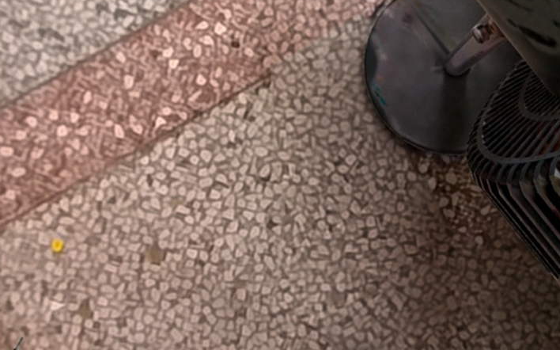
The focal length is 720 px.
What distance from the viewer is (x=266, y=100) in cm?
128.0

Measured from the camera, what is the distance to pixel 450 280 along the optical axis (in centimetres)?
124.8

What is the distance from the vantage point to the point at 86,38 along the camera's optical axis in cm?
131.1

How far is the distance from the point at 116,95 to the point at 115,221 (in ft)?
0.724

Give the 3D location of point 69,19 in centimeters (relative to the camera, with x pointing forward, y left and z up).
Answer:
(131.4, 36.7, 27.3)

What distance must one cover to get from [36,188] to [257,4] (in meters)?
0.505

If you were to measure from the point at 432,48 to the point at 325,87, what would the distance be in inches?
7.75

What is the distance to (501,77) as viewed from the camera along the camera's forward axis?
1.214 metres

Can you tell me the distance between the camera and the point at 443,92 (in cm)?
121.8

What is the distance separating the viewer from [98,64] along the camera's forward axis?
130.8cm

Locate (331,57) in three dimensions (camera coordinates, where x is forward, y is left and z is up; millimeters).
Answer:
(1271, -92, 207)

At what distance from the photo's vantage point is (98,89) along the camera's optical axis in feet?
4.289

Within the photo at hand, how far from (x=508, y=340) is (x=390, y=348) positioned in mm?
208

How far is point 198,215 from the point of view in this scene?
128.7 cm

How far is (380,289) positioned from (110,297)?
47.6cm

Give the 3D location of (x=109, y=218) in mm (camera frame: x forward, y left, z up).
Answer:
(1302, 297, -77)

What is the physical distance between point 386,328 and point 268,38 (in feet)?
1.804

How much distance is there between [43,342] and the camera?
4.307 feet
